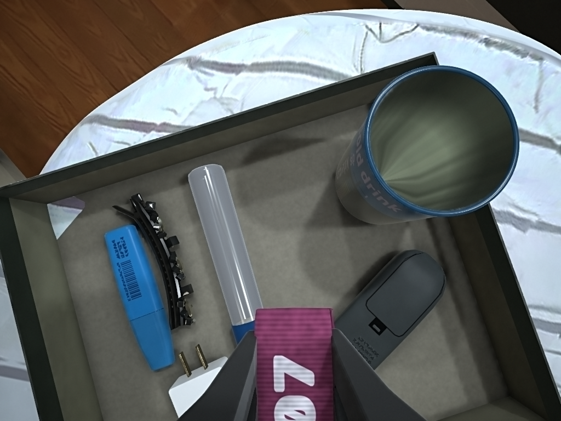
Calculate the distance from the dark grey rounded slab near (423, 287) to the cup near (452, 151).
9.3 centimeters
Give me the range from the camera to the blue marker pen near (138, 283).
25.6 centimeters
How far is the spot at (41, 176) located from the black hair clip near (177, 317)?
12.4 centimeters
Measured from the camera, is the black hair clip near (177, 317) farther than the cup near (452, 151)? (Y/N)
Y
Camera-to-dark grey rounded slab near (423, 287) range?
24.8 centimeters
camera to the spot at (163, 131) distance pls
28.1 centimeters
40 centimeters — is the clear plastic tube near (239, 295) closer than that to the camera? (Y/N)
Y
